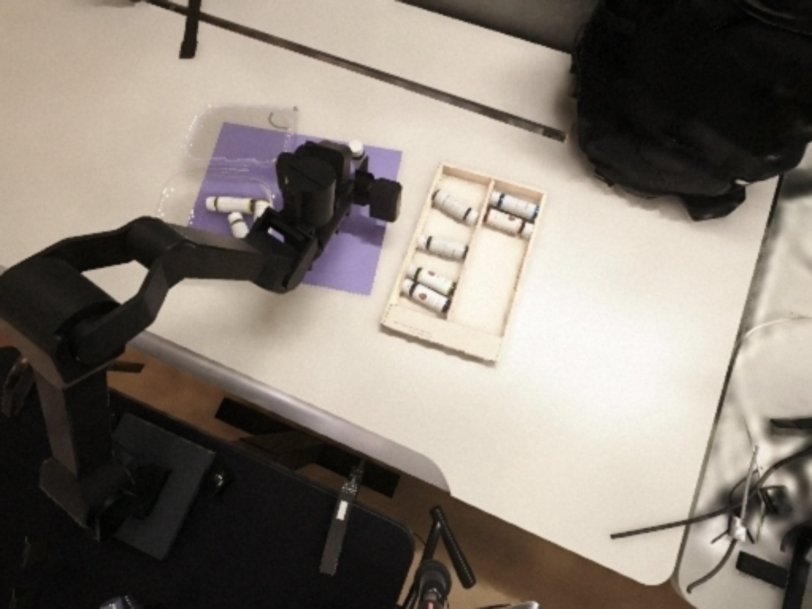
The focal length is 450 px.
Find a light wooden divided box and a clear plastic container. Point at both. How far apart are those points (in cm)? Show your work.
Light wooden divided box: pixel (495, 248), depth ≈ 71.1 cm
Clear plastic container: pixel (265, 126), depth ≈ 76.8 cm
Offset across the image ≈ 44.2 cm
Depth offset = 76.8 - 71.1 = 5.7 cm
Total distance = sqrt(offset across the image^2 + depth offset^2) = sqrt(44.2^2 + 5.7^2) = 44.6 cm
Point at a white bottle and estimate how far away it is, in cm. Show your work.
Pixel: (514, 203)
Edges: (498, 199), (537, 213)
Size in the image = sqrt((537 - 498)^2 + (213 - 199)^2) = 41 px
Real size ≈ 6.5 cm
Depth = focal length * real size / size in the image = 450 * 6.5 / 41 = 71.3 cm
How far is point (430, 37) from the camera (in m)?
0.813
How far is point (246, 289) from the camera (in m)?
0.716
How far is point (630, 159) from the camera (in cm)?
69.0
